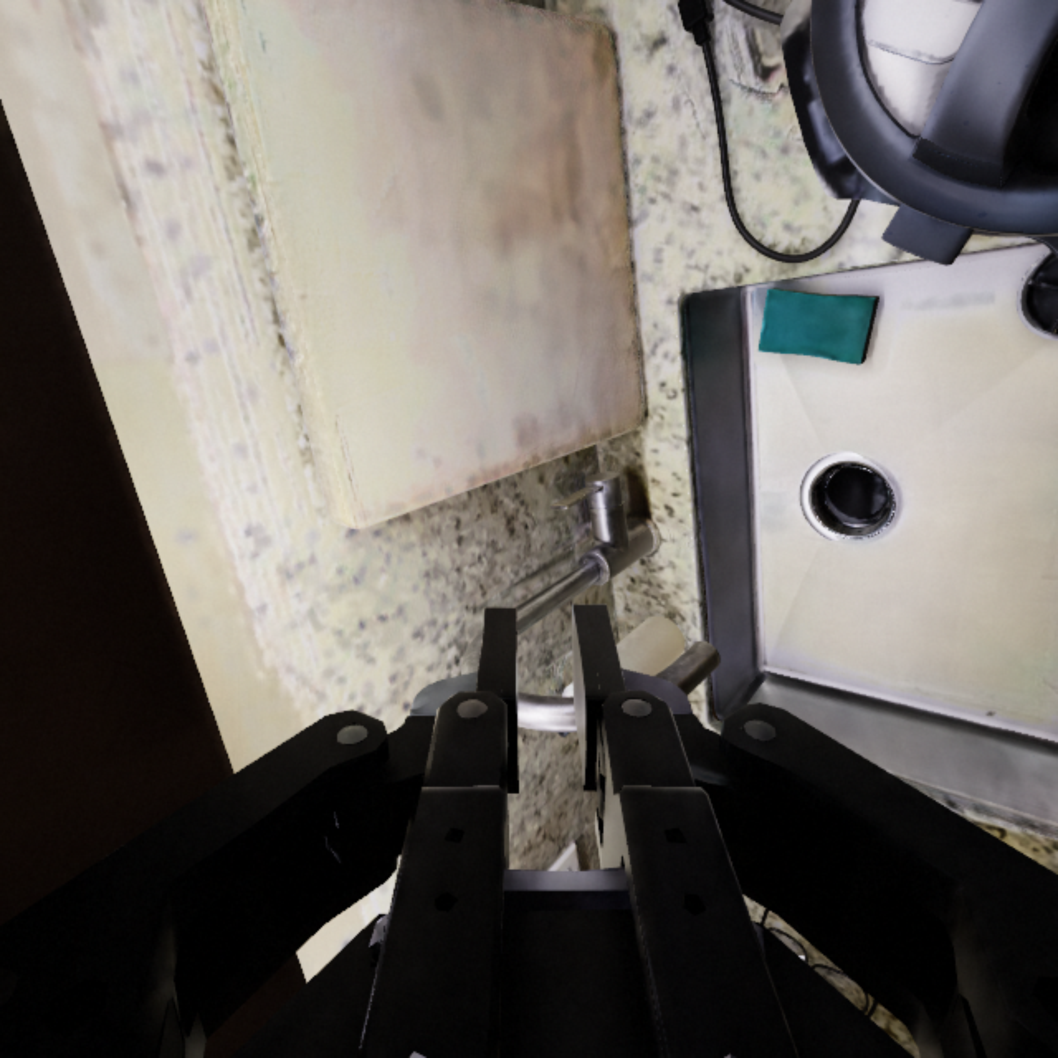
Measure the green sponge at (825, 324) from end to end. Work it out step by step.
True span ≈ 11.4 cm
Edge pixels: (764, 316), (872, 331)
Apparent span = sqrt((872 - 764)^2 + (331 - 316)^2) = 109 px
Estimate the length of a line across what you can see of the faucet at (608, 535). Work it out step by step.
True span ≈ 8.0 cm
Edge pixels: (589, 507), (629, 566)
Apparent span = sqrt((629 - 589)^2 + (566 - 507)^2) = 71 px
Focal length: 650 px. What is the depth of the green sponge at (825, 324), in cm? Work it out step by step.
Distance = focal length * true span / apparent span = 650 * 11.4 / 109 = 68.0 cm
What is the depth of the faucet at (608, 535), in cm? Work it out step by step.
Distance = focal length * true span / apparent span = 650 * 8.0 / 71 = 73.2 cm
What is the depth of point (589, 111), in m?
0.600
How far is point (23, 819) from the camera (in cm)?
13.7
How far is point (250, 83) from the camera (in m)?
0.405
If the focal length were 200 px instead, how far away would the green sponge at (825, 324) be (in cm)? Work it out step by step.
Distance = focal length * true span / apparent span = 200 * 11.4 / 109 = 20.9 cm
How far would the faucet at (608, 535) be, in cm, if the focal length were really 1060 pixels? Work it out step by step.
Distance = focal length * true span / apparent span = 1060 * 8.0 / 71 = 119.4 cm
